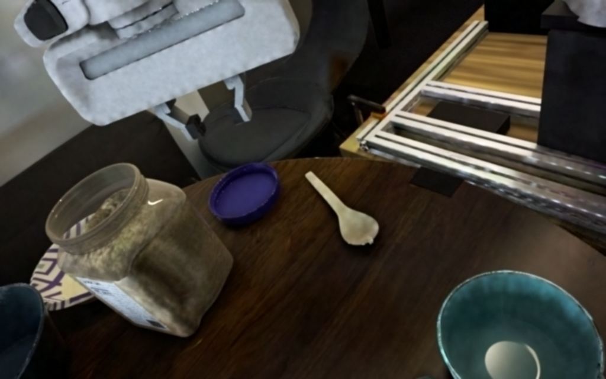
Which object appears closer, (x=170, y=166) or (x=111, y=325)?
(x=111, y=325)

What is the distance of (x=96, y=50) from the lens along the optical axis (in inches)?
11.88

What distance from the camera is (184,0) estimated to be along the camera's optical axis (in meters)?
0.280

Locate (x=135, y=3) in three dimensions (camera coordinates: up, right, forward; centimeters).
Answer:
(12.2, -11.0, 25.9)

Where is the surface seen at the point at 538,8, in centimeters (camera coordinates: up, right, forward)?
(42.0, 54.7, 91.4)

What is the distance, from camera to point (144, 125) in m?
1.553

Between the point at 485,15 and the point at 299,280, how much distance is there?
0.945 metres

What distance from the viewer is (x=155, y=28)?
0.295 metres

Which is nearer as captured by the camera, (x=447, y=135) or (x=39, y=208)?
(x=447, y=135)

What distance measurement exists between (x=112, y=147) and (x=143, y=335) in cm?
127.0

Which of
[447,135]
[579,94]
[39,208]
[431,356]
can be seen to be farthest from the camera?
[39,208]

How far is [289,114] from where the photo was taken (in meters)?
1.818

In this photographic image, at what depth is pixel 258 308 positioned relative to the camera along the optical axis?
1.275 ft

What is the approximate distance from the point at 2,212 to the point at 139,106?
4.624ft

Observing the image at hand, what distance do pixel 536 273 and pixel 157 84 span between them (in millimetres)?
347

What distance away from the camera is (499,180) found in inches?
25.84

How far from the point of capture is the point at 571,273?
0.315 meters

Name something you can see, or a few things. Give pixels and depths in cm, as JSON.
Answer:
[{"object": "purple lid", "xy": [253, 180], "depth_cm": 52.6}, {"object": "wooden spoon", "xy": [364, 224], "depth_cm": 41.3}, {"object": "flat black block", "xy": [475, 117], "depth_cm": 78.2}]
